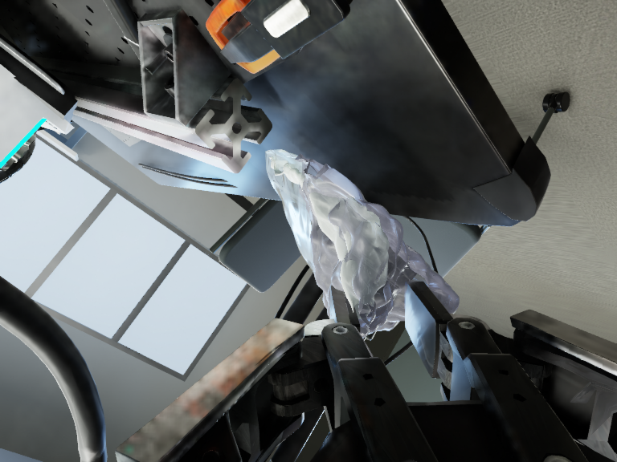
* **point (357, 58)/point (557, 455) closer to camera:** point (557, 455)
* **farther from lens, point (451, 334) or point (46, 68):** point (46, 68)
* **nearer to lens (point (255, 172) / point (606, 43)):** point (255, 172)
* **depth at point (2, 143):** 33.3 cm
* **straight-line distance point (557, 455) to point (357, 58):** 15.0 cm
